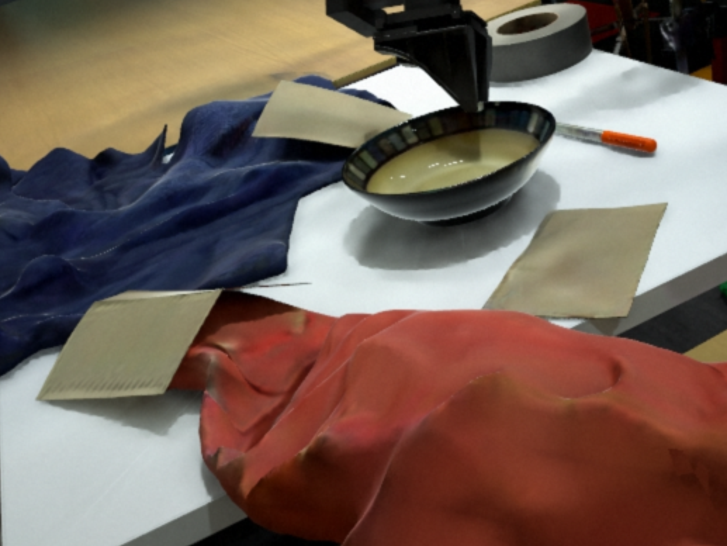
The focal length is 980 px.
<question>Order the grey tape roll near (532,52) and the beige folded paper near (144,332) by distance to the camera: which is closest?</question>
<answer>The beige folded paper</answer>
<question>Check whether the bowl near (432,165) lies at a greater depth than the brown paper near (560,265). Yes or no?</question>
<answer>Yes</answer>
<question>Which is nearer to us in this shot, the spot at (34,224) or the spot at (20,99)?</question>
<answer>The spot at (34,224)</answer>
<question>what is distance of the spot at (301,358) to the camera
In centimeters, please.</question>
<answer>74.3 centimetres</answer>
